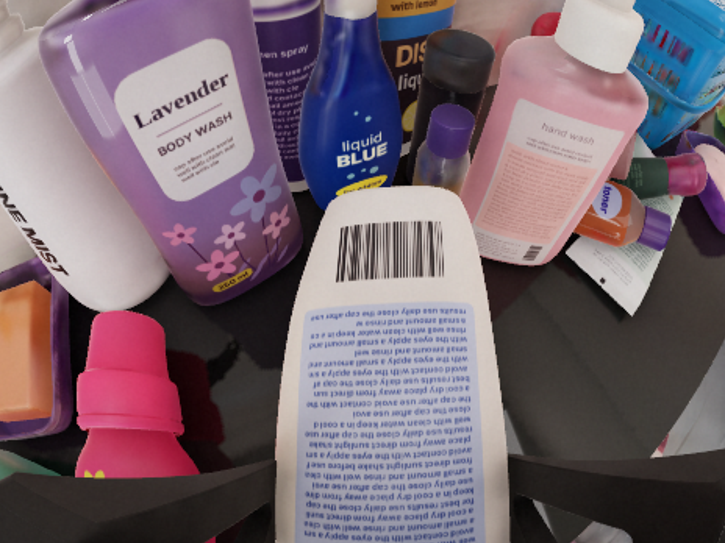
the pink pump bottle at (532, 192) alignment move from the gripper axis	right 6.7 cm; up 9.4 cm
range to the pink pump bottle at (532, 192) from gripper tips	12.8 cm
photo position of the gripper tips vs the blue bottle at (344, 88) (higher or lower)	lower
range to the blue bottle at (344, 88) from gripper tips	14.8 cm
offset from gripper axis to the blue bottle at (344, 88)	left 1.7 cm; up 13.8 cm
